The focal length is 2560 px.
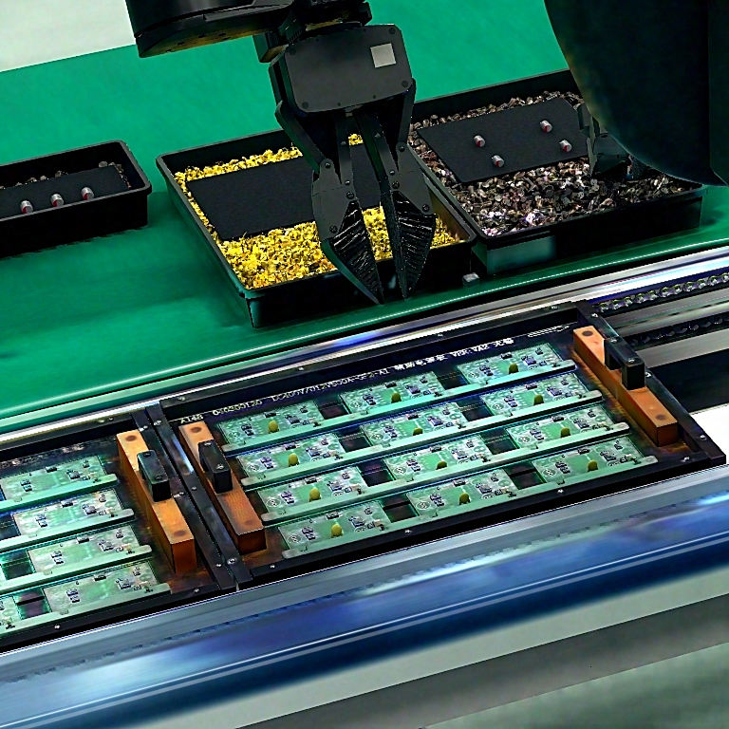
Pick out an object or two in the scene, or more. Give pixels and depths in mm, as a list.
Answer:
- black carrier [193,439]: 1673 mm

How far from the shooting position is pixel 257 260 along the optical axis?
1861 mm

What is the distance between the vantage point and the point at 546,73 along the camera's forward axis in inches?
81.39

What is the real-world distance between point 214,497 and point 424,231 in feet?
0.722

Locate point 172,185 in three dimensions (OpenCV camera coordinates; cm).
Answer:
(-14.6, -13.6, 194.8)

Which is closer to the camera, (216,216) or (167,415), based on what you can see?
(167,415)

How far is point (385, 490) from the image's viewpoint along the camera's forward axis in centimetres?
162.3

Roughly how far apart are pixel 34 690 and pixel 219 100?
797 millimetres

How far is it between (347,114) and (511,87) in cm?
41.2

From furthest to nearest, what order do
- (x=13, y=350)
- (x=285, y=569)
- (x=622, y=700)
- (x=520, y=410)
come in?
(x=622, y=700), (x=13, y=350), (x=520, y=410), (x=285, y=569)

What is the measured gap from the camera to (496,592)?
60.09 inches

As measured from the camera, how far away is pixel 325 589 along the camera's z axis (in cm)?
153.7

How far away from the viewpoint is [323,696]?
4.954ft

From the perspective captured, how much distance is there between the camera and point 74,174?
200.8cm

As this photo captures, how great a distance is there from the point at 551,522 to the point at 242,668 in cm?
21.8

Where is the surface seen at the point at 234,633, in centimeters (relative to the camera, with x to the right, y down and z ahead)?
(-7.7, 15.9, 151.3)

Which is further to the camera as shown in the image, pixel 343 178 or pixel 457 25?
pixel 457 25

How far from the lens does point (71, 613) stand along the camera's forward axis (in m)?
1.535
